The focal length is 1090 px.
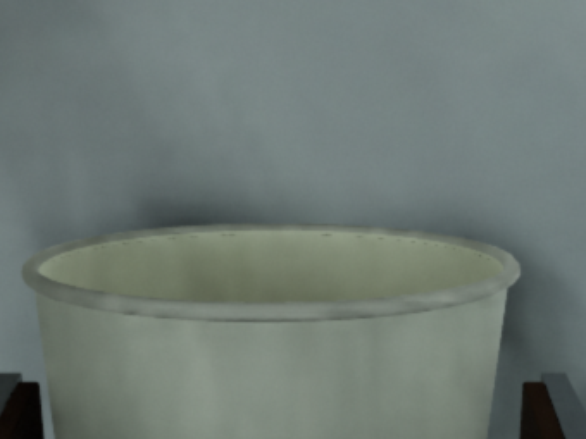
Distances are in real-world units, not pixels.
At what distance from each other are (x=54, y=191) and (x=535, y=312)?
95mm

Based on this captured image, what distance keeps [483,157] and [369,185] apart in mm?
22

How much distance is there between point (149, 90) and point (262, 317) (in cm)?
9.2

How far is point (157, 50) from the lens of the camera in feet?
0.694

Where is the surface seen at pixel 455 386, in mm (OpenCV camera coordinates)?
(22, 22, 146)

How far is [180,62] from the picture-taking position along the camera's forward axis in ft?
0.691

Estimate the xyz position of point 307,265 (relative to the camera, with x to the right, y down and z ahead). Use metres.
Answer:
(0.003, 0.008, 0.202)

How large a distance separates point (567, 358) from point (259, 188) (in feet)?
0.211

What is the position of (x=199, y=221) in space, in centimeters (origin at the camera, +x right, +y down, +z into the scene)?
(-1.8, 0.0, 20.9)

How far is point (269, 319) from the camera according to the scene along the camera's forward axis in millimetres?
131

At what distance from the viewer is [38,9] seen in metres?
0.218

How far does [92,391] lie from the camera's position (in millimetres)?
144

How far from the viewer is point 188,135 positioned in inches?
8.27

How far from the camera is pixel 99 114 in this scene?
8.44 inches

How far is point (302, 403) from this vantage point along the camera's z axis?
136mm

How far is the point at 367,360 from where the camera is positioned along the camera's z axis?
13.6cm

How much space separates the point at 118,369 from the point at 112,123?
8.4 cm
